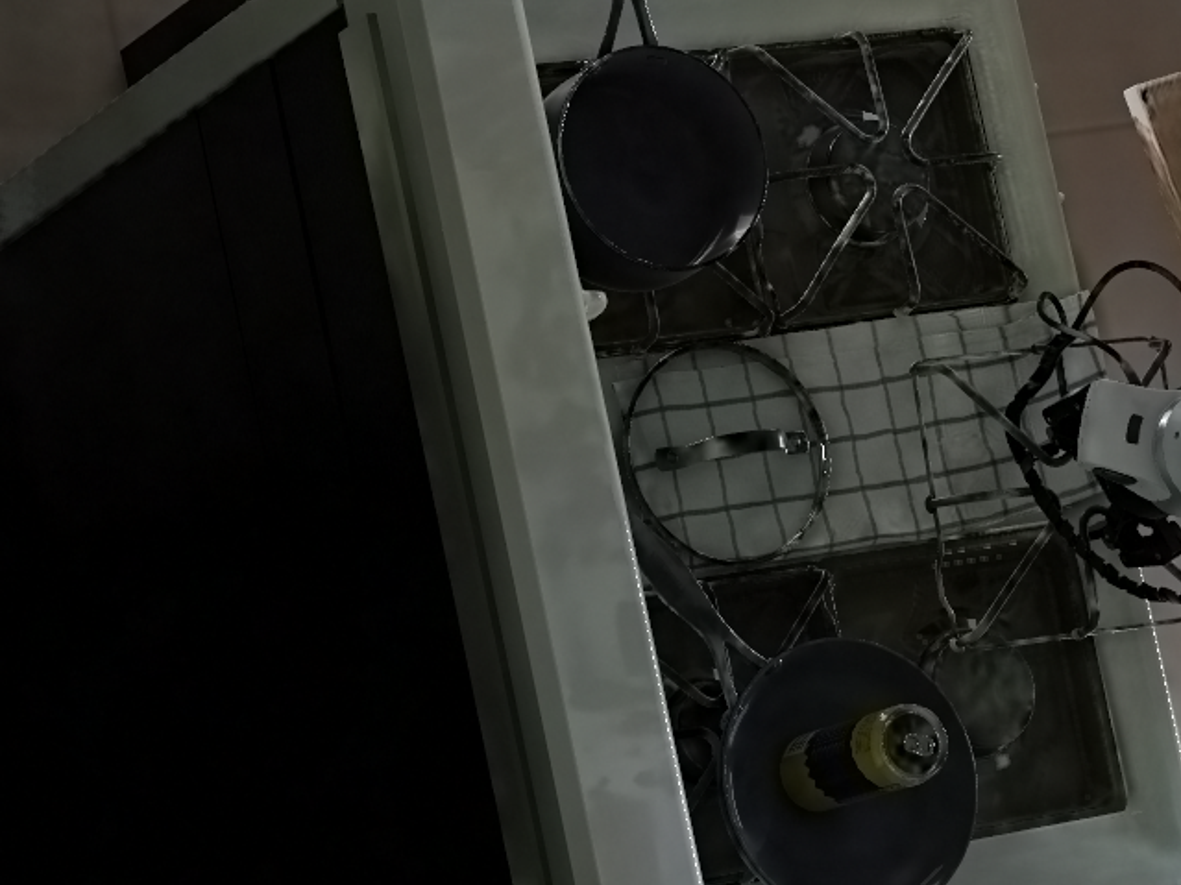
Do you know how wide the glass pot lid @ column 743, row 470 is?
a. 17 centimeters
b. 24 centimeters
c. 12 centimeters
a
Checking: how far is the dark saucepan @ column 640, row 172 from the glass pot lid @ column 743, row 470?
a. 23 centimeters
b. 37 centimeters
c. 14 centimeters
a
